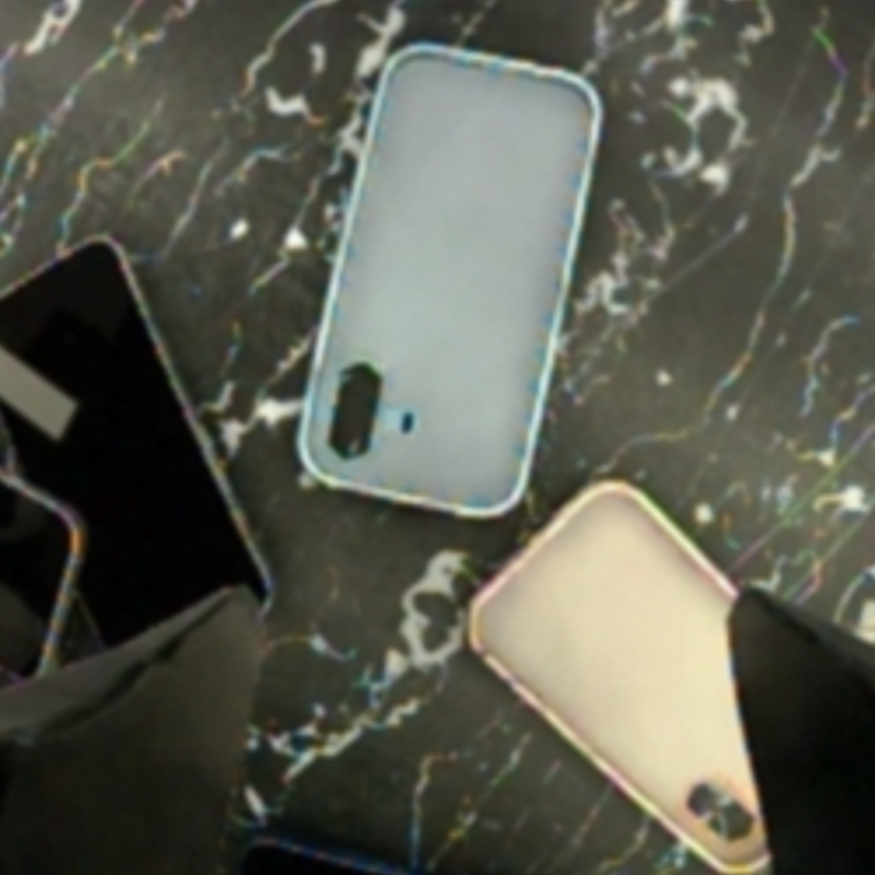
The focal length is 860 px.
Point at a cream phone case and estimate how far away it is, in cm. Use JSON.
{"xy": [603, 638], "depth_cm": 28.2}
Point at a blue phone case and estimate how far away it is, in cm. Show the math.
Position in the image: (512, 211)
Edges: (403, 500), (498, 56)
Size in pixels = √((498 - 403)² + (500 - 56)²) = 454 px
Actual size ≈ 15.6 cm
Depth = focal length × actual size / size in pixels = 860 × 15.6 / 454 = 29.6 cm
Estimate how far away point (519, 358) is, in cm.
28.3
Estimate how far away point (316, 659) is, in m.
0.29
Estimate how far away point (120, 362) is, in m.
0.28
